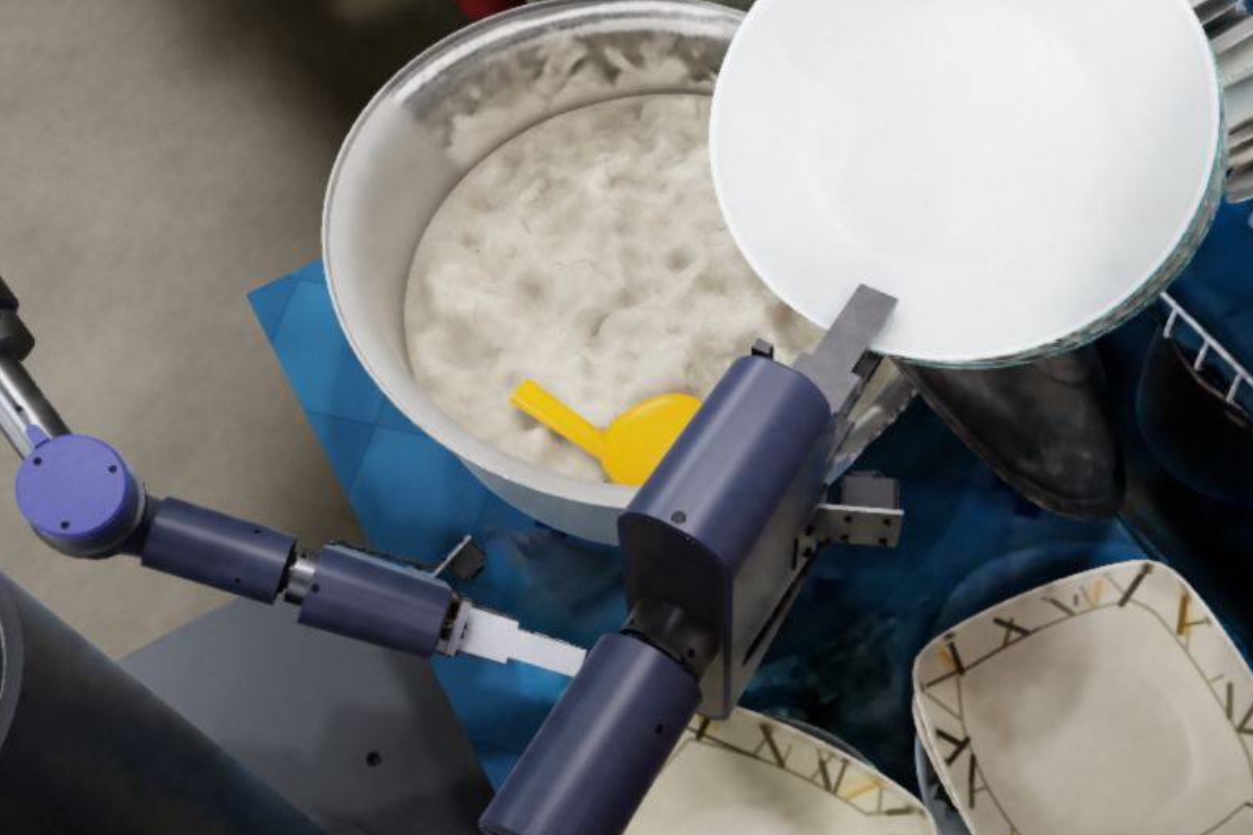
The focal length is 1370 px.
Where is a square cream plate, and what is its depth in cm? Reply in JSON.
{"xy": [1077, 681], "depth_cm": 95.2}
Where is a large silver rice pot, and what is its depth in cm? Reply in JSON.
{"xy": [618, 40], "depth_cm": 107.6}
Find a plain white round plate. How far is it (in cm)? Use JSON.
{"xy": [876, 66], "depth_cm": 65.3}
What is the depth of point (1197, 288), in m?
0.93
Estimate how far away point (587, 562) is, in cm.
104.9
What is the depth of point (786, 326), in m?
1.01
